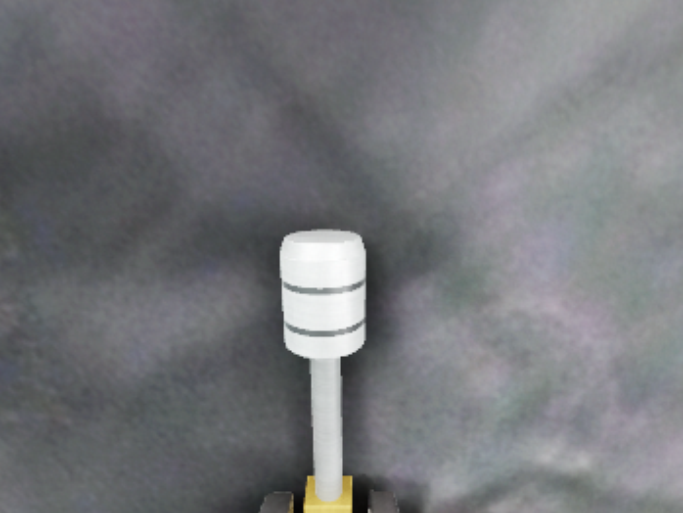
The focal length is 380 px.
- how far is it the piston @ 310,304 to pixel 18,134
A rough figure will do. Tell me briefly.
- Around 3 inches, point to point.
- Range to the piston @ 310,304? A rough figure will do. Tell me briefly.
- I'd say 3 inches.
- Find the depth of pixel 314,206. A rough figure will do. Tell me briefly.
- Somewhere near 4 inches.
- Pixel 468,159 — depth? A rough figure will do. Tell me briefly.
- Maybe 3 inches.
- Kindly provide the distance between pixel 515,61 and pixel 331,371. A rough figure will do. Tell me briefly.
- Estimated: 3 inches.
- I want to know how far pixel 18,134 is from the camera. A rough figure will do. Tell me briefly.
- Roughly 3 inches from the viewpoint.
- Tell me the distance between the camera and pixel 527,494. A rough figure will do. Tell me briefly.
- Close to 4 inches.
- Tell me if pixel 593,0 is nearer to the camera than 5.4 inches.
- yes
